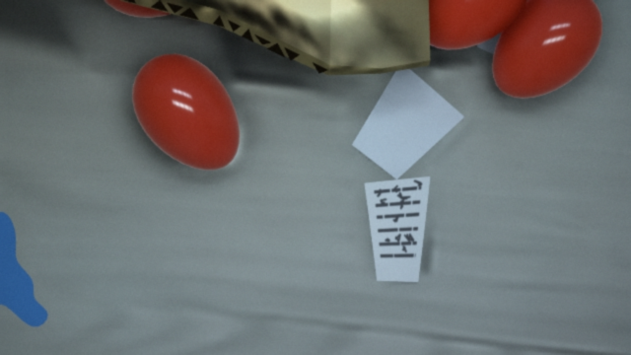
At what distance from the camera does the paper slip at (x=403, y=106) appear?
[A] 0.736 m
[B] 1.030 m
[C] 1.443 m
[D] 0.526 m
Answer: D
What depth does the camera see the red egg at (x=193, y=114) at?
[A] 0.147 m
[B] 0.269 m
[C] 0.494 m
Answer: C
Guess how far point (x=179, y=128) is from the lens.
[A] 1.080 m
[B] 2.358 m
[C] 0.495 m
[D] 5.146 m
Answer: C
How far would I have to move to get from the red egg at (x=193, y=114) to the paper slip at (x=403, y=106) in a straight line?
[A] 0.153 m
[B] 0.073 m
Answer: B
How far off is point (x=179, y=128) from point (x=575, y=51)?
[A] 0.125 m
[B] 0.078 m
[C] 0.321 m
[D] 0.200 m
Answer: A
